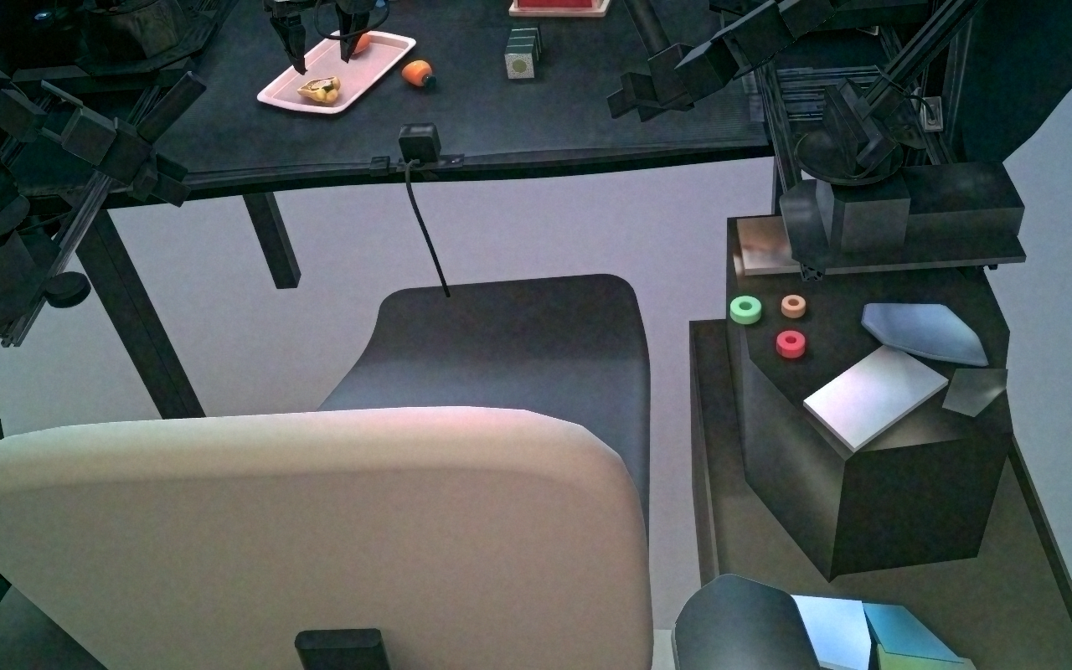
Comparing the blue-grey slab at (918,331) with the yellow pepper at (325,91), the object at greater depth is the yellow pepper.
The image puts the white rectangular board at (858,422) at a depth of 44.5 inches.
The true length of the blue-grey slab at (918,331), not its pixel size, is 5.1 inches.
